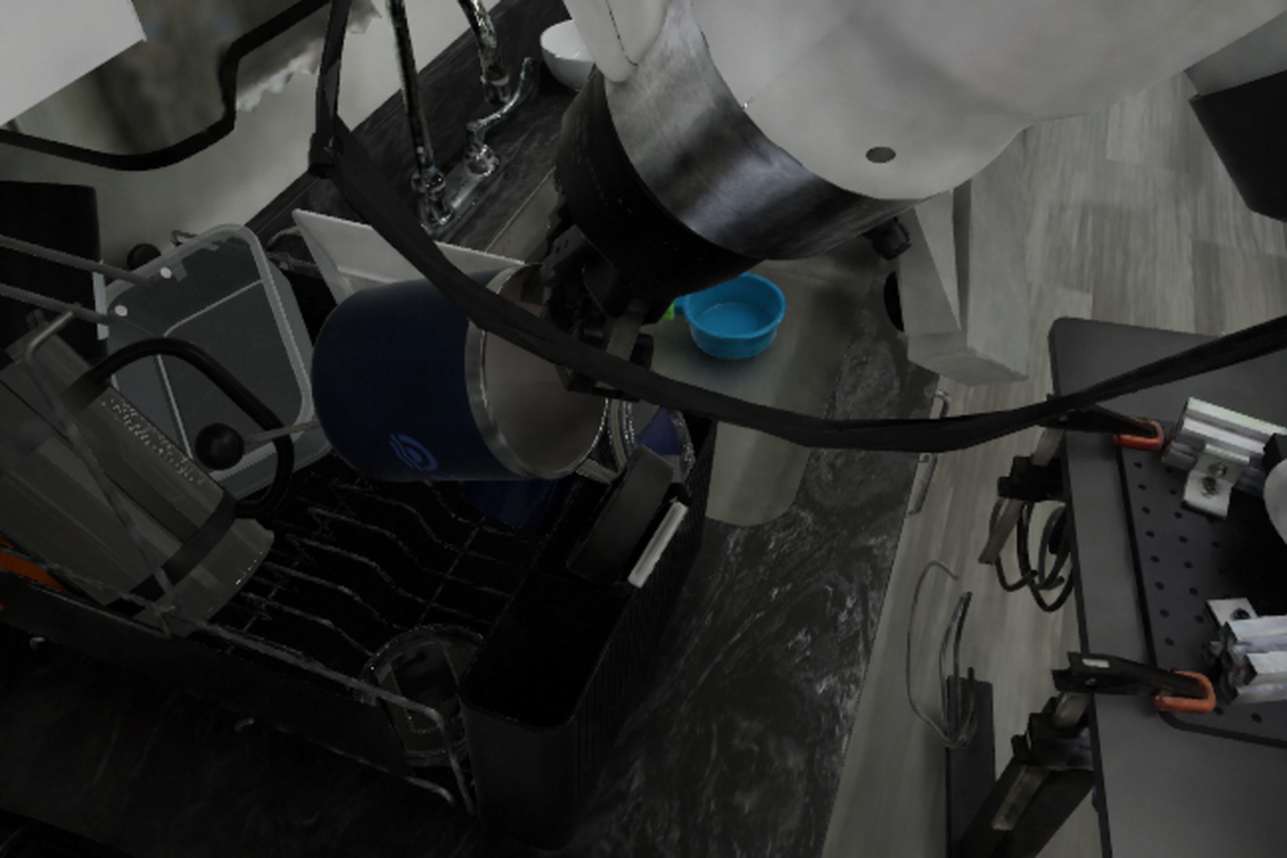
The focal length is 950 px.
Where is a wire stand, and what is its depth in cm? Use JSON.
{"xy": [30, 348], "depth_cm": 37.4}
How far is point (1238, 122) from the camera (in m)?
0.21
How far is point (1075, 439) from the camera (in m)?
0.86
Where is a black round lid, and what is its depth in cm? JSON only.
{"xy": [592, 555], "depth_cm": 49.8}
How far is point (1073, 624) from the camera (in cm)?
168.9
